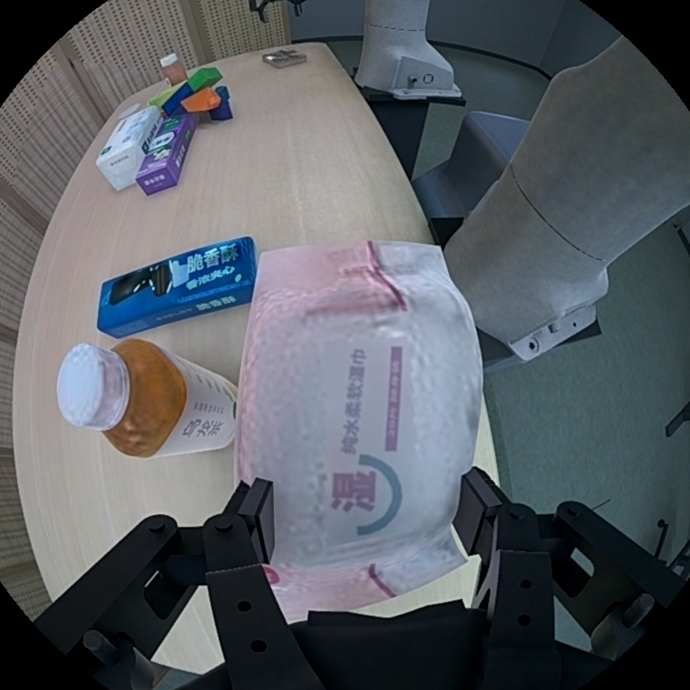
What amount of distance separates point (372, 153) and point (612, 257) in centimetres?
33.6

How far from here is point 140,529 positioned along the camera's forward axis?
0.167 ft

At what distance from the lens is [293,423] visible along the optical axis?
91mm

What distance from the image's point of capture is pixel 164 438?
12.5cm

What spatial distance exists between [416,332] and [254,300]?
0.07 meters

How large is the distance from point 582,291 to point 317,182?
0.32 m

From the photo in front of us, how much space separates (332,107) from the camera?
387 mm

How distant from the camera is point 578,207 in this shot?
0.366 feet

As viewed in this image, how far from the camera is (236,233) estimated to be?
0.31m

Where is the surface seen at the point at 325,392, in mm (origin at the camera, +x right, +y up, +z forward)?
(-6, -16, 94)

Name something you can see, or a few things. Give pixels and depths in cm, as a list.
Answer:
- pink wet wipes pack [385,406]: 9.2 cm
- orange drink bottle [201,419]: 15.6 cm
- white tissue pack [125,143]: 27.3 cm
- purple toothpaste box [164,152]: 30.7 cm
- blue small box [151,296]: 24.1 cm
- brown package [292,56]: 44.3 cm

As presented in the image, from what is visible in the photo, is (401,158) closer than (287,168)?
No

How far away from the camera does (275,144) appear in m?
0.35

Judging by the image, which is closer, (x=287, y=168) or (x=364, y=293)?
(x=364, y=293)

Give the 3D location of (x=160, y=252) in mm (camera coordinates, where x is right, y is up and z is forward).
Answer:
(-234, 118, 302)

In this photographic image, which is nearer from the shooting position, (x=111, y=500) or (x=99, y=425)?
(x=99, y=425)

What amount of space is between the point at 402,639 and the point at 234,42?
153.7 cm

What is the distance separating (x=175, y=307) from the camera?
0.25 meters
